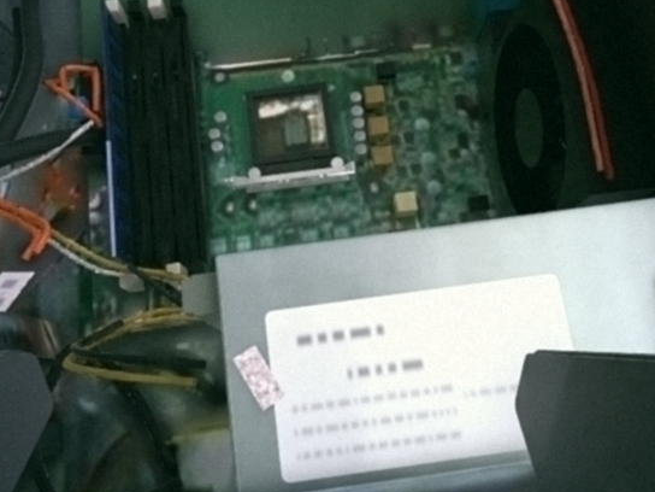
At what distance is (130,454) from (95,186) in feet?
0.455

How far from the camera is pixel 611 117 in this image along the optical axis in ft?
0.715

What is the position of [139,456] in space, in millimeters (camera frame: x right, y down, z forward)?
(-93, 104, 306)

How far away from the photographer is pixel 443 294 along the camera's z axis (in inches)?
6.71

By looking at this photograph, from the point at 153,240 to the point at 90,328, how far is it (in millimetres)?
57

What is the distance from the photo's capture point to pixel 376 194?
325 millimetres

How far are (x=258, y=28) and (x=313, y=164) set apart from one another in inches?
3.47

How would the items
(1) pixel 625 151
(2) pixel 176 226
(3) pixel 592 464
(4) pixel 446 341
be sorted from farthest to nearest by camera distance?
(2) pixel 176 226
(1) pixel 625 151
(4) pixel 446 341
(3) pixel 592 464

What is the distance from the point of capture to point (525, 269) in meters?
0.172

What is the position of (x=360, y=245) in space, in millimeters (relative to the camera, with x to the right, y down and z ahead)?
(9, 0, 175)

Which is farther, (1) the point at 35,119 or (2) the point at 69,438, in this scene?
(1) the point at 35,119

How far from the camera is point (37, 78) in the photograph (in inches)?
11.44

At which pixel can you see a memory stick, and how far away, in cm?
[117, 93], 31.7 cm

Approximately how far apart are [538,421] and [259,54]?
0.982ft

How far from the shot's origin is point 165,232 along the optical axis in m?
0.322

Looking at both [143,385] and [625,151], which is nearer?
[625,151]

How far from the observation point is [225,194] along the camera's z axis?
1.072ft

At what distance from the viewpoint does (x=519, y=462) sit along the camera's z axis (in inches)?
6.25
